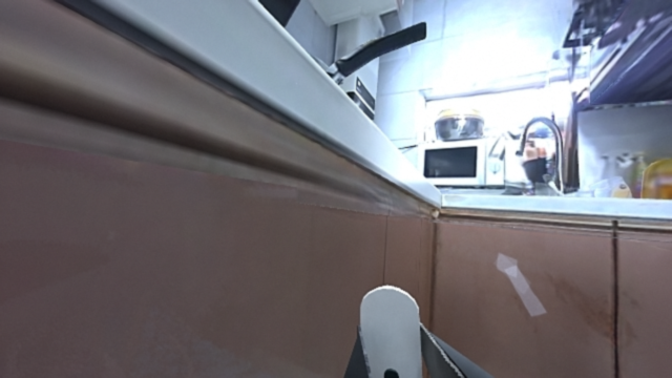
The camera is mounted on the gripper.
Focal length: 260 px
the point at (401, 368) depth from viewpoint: 6.9 cm.
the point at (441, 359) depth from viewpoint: 5.7 cm.
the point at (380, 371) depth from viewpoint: 7.0 cm.
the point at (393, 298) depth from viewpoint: 7.2 cm.
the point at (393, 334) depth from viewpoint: 7.0 cm.
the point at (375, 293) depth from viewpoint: 7.3 cm.
